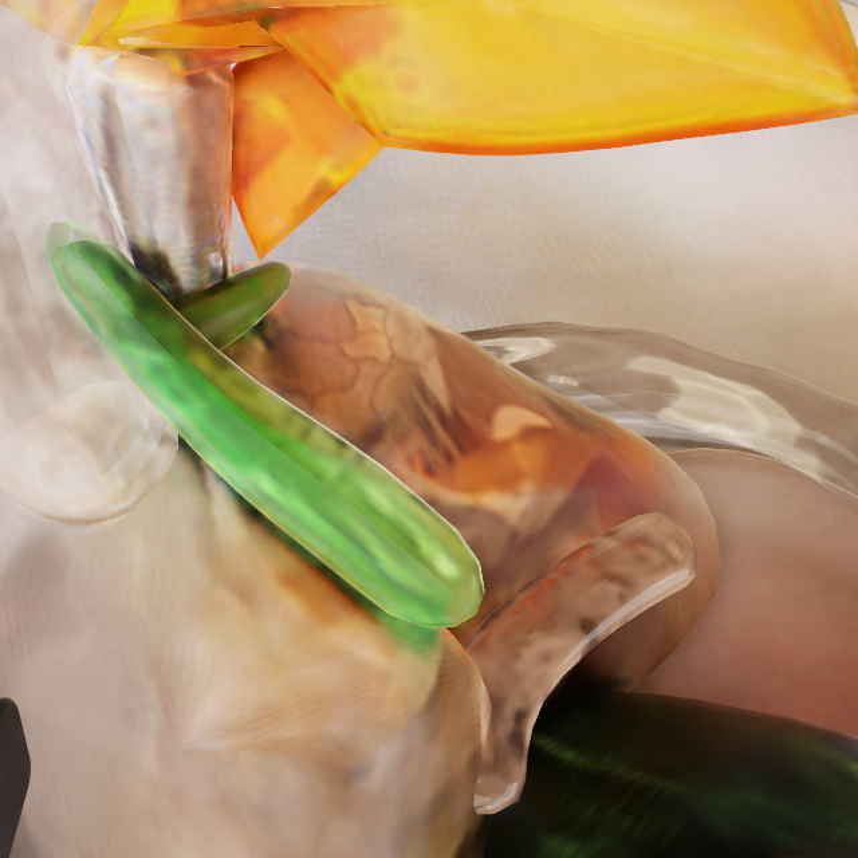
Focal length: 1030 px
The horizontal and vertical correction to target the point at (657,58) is 1.1 in right and 2.1 in up.
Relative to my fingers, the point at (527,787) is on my right.
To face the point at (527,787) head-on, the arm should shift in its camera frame down.
